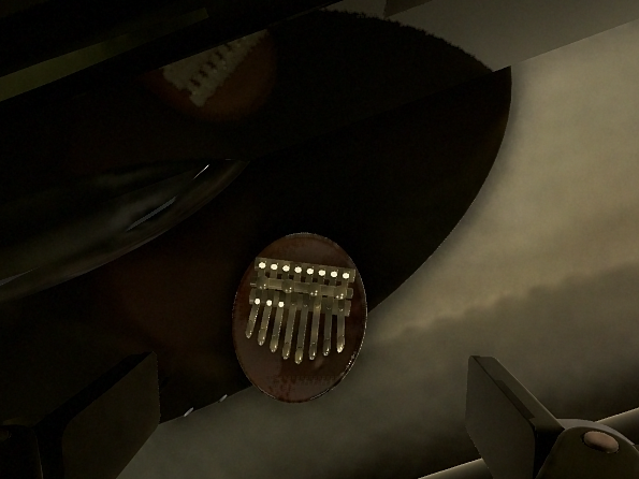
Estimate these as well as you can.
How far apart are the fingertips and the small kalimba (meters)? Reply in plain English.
About 0.04m straight-line.
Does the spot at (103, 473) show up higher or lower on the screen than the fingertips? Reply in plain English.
In the shot, the spot at (103, 473) appears lower than the fingertips.
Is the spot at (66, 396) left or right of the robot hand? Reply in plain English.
Left, as far as I can tell.
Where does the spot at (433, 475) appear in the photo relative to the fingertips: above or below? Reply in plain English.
In the photo, the spot at (433, 475) is below the fingertips.
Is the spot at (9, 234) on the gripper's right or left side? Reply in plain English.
The answer is left.
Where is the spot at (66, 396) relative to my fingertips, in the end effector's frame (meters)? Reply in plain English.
You'd move 0.12m left, 0.04m down and 0.06m forward.
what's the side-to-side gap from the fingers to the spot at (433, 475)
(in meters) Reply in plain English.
Maybe 0.05m right.
